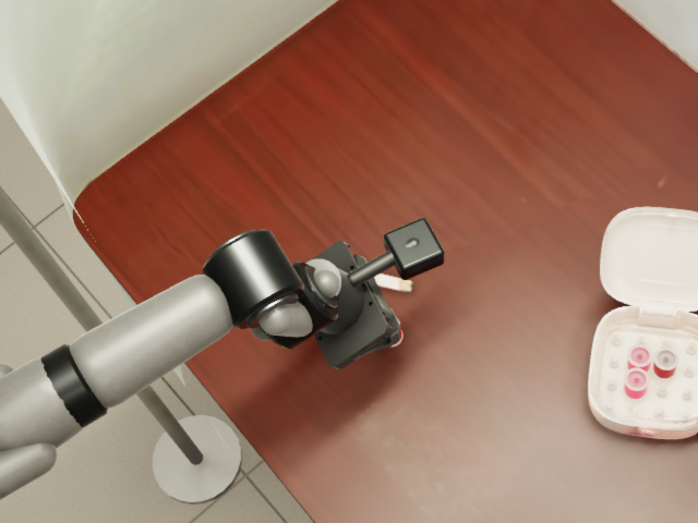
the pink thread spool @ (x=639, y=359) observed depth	4.1 feet
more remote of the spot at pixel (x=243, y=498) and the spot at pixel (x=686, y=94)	The spot at pixel (x=243, y=498)
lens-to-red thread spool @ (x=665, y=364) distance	4.0 feet
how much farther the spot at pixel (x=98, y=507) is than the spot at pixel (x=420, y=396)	2.6 feet
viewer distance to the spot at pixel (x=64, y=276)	4.9 feet
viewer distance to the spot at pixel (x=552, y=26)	4.7 feet
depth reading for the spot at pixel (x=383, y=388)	4.2 feet
